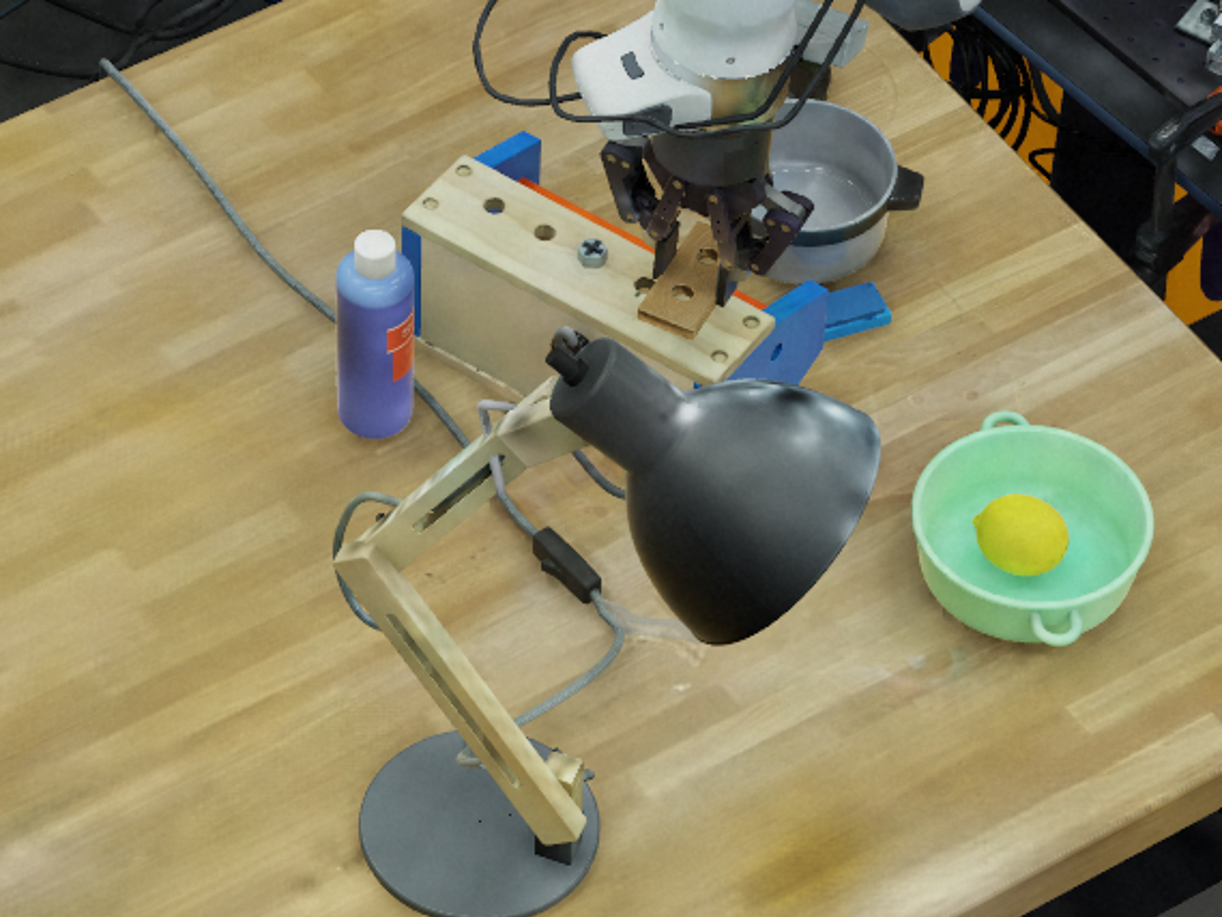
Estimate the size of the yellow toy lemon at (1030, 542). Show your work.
True size ≈ 5.8 cm
Edges: (990, 502), (1054, 566)
Size in pixels = √((1054 − 990)² + (566 − 502)²) = 91 px
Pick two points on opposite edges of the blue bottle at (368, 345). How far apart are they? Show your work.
True size ≈ 5.0 cm
Edges: (337, 345), (413, 345)
Size in pixels = 413 − 337 = 76 px
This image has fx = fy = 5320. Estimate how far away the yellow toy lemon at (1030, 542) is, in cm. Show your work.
Distance from the camera = focal length × true size / size in pixels = 5320 × 5.8 / 91 = 339.1 cm
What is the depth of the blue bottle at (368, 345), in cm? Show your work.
Distance from the camera = focal length × true size / size in pixels = 5320 × 5.0 / 76 = 350.0 cm
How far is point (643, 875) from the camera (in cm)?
327.4
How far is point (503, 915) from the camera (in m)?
3.241
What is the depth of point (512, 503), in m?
3.455
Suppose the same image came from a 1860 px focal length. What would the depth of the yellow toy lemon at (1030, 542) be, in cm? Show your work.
Distance from the camera = focal length × true size / size in pixels = 1860 × 5.8 / 91 = 118.5 cm
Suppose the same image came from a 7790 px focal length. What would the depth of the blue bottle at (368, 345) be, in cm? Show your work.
Distance from the camera = focal length × true size / size in pixels = 7790 × 5.0 / 76 = 512.5 cm
